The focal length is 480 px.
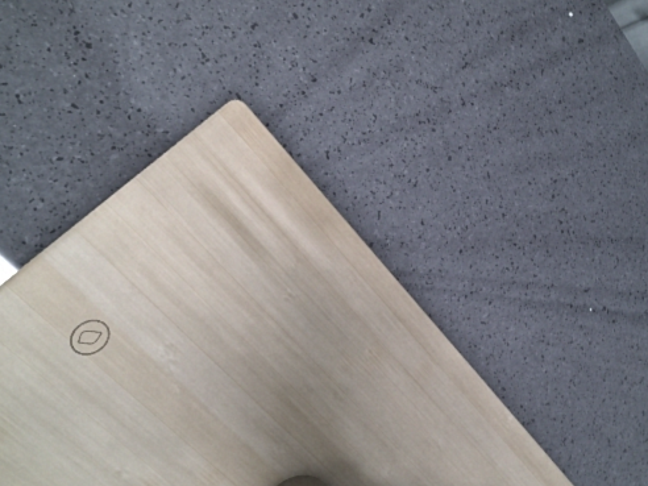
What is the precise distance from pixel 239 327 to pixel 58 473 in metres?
0.10

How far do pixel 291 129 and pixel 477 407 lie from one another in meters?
0.22

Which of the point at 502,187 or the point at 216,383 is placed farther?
the point at 502,187

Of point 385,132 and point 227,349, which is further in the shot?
point 385,132

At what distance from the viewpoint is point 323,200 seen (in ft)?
0.93

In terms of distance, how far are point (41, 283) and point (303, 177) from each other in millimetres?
141

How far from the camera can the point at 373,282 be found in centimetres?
29.6

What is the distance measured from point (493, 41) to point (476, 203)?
12.7 centimetres

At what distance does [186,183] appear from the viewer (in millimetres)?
257

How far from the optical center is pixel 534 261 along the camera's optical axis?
0.37 meters

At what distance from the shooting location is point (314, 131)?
0.995 ft

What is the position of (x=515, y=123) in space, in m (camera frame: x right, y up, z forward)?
(0.150, 0.094, 0.364)

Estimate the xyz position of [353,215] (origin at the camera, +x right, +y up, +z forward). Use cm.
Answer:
(1.9, 1.8, 31.3)

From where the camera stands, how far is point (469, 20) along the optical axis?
1.146 feet

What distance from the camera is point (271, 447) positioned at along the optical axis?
272 millimetres

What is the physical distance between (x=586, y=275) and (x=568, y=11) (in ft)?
0.73

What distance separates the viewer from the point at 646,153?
1.381 feet

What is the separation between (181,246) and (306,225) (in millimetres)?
70

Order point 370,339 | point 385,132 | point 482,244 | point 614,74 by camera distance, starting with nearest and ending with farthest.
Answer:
1. point 370,339
2. point 385,132
3. point 482,244
4. point 614,74

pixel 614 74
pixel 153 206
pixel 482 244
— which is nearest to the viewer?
pixel 153 206

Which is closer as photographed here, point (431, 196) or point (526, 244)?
point (431, 196)

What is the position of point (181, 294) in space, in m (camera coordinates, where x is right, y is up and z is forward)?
(-0.074, -0.026, 0.255)

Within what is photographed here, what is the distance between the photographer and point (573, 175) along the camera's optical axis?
0.39 meters
